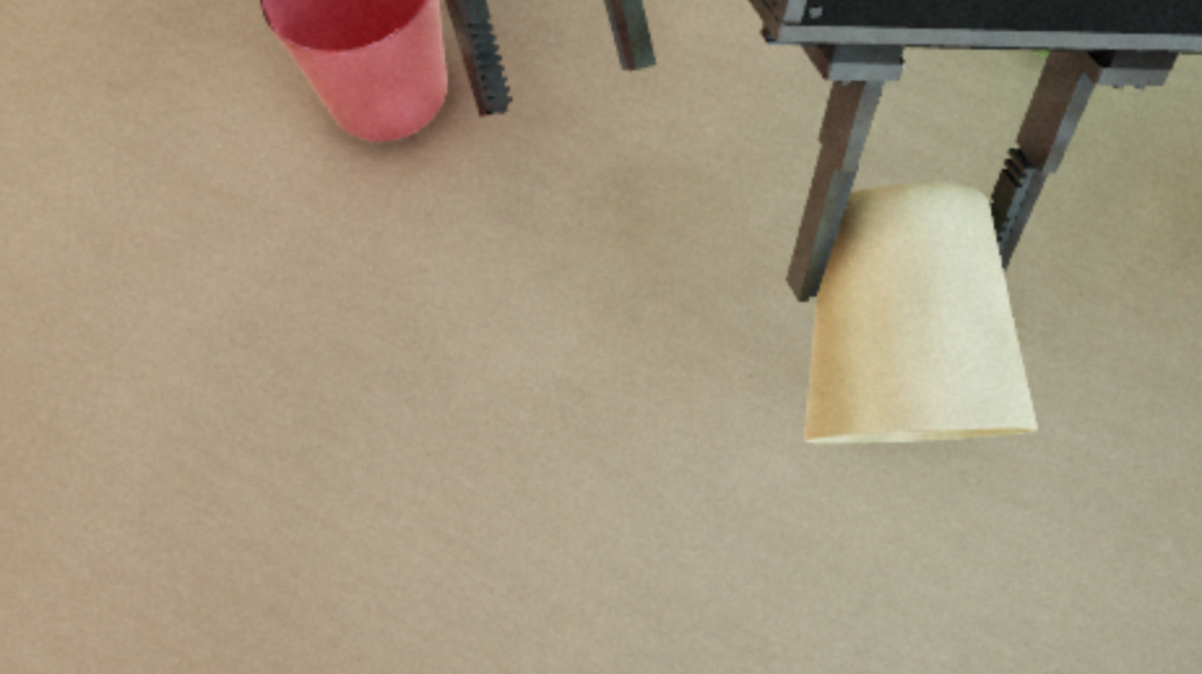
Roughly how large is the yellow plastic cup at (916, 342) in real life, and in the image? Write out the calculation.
True span ~ 8.4 cm
Endpoints: (908, 185), (921, 439)
Span in pixels = sqrt((921 - 908)**2 + (439 - 185)**2) = 254 px
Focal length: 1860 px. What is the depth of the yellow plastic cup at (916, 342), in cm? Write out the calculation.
Distance = focal length * true span / span in pixels = 1860 * 8.4 / 254 = 61.5 cm
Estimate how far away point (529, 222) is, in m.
0.810
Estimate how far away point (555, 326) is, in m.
0.782
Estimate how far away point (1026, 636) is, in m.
0.680
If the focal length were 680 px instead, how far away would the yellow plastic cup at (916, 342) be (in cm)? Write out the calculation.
Distance = focal length * true span / span in pixels = 680 * 8.4 / 254 = 22.5 cm
